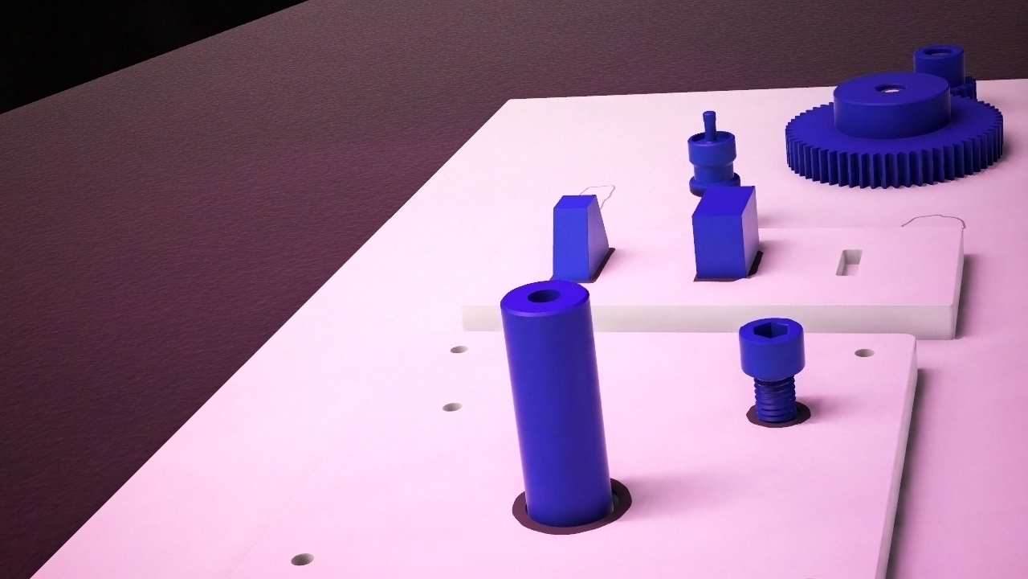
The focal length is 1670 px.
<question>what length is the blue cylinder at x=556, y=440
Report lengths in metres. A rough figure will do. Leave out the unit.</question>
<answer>0.04</answer>
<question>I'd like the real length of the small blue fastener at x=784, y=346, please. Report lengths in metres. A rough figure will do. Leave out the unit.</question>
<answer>0.02</answer>
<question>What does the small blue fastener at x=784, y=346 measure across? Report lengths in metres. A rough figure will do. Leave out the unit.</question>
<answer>0.01</answer>
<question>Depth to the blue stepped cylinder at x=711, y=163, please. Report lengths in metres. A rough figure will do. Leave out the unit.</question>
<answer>0.44</answer>
